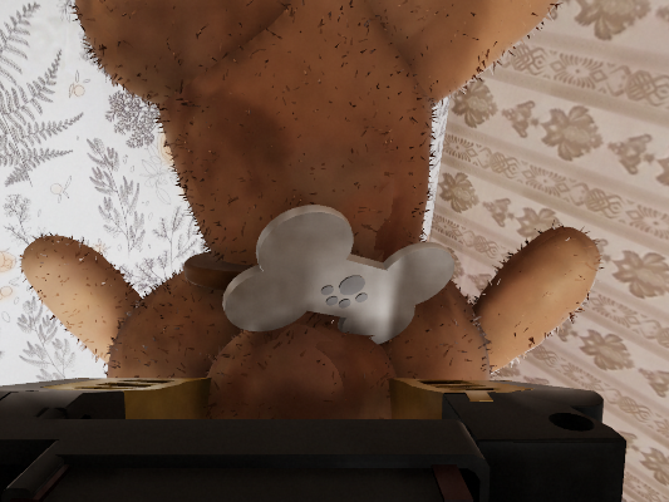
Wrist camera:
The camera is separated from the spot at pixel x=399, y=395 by 12 cm.
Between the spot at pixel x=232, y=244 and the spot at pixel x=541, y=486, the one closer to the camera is the spot at pixel x=541, y=486.
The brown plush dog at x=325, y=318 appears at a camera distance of 14 cm.
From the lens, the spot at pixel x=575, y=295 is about 17 cm away.
